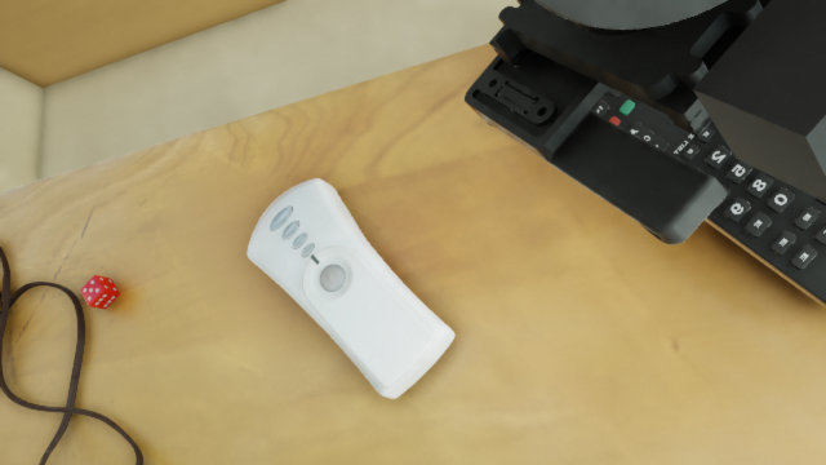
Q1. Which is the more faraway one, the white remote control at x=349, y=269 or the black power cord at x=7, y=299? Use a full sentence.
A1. For the white remote control at x=349, y=269 versus the black power cord at x=7, y=299, the deeper object is the black power cord.

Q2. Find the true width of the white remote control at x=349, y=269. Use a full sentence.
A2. The white remote control at x=349, y=269 is approximately 0.048 metres in width.

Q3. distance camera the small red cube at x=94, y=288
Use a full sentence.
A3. The z-distance from the camera to the small red cube at x=94, y=288 is 0.465 metres.

